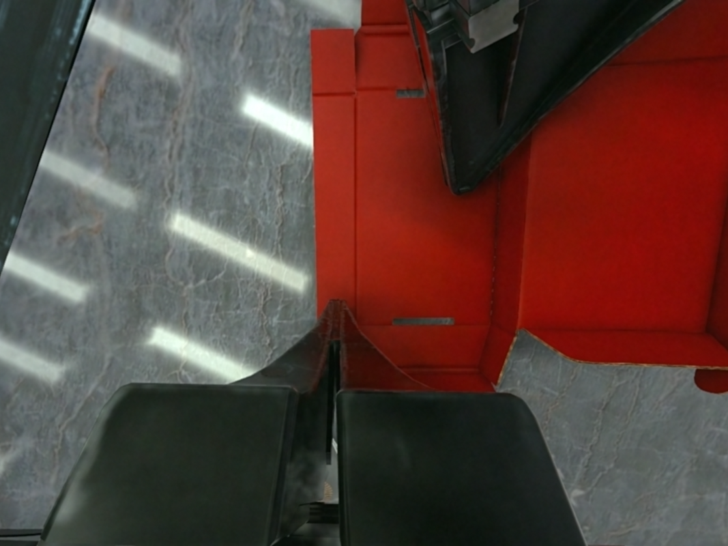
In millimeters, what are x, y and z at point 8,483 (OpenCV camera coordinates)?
(-231, 136, 157)

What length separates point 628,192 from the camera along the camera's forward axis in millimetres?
129

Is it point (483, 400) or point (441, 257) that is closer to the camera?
point (483, 400)

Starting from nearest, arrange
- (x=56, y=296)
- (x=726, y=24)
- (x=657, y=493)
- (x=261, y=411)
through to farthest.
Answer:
1. (x=261, y=411)
2. (x=726, y=24)
3. (x=56, y=296)
4. (x=657, y=493)

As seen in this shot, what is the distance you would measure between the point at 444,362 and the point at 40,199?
0.247 m

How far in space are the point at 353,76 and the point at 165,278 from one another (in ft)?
0.492

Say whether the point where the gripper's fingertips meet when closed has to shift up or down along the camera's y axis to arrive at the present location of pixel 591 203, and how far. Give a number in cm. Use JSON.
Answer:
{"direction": "up", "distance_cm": 4.2}

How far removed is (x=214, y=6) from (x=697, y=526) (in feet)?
1.358

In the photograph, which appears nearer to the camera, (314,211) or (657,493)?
(314,211)

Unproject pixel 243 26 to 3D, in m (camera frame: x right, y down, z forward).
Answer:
(-0.063, -0.126, 0.135)

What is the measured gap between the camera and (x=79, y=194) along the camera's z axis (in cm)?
13.9

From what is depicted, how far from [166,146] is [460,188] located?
0.158 meters

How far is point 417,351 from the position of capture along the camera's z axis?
161mm

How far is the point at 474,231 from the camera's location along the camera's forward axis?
0.507ft

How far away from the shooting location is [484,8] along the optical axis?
56 mm

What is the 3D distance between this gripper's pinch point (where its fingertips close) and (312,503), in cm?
8.1

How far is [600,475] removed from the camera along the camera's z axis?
18.2cm

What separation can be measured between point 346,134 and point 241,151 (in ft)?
0.187

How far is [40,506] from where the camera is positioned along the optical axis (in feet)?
0.528

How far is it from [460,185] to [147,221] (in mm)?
170

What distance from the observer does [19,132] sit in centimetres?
13.4

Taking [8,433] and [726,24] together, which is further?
[8,433]

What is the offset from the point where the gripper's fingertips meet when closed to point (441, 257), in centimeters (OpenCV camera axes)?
(5.4, -2.0, 1.8)

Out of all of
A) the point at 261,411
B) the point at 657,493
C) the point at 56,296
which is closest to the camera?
the point at 261,411

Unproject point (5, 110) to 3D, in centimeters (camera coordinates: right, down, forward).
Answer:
(-19.5, -8.8, 13.2)

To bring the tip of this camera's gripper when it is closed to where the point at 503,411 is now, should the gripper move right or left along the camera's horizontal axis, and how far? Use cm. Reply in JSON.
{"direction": "right", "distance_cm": 2.8}

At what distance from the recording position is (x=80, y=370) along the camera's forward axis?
15.1cm
